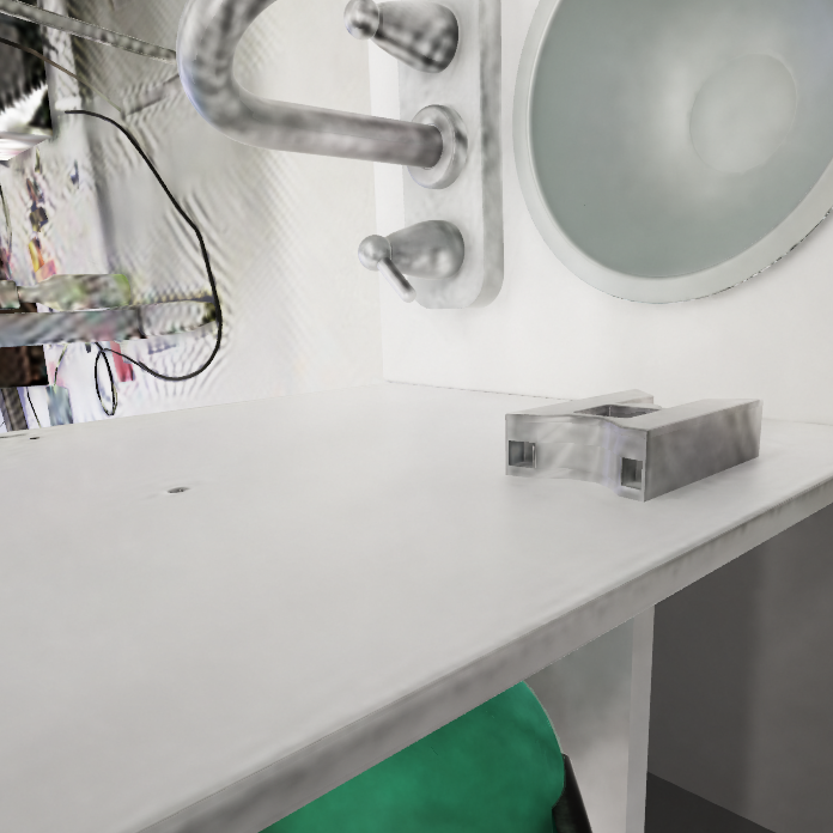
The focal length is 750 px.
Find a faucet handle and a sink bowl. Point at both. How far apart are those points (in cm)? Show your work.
Faucet handle: at (389, 26), depth ≈ 33.6 cm
Sink bowl: at (736, 123), depth ≈ 34.5 cm
Difference across the image ≈ 16.4 cm
Depth difference = 34.5 - 33.6 = 0.9 cm
Straight-line distance = sqrt(difference across the image^2 + depth difference^2) = sqrt(16.4^2 + 0.9^2) = 16.4 cm
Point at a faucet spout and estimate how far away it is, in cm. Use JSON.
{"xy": [219, 12], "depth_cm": 24.0}
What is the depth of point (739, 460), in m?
0.226
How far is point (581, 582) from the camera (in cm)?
13.8
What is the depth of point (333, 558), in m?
0.155
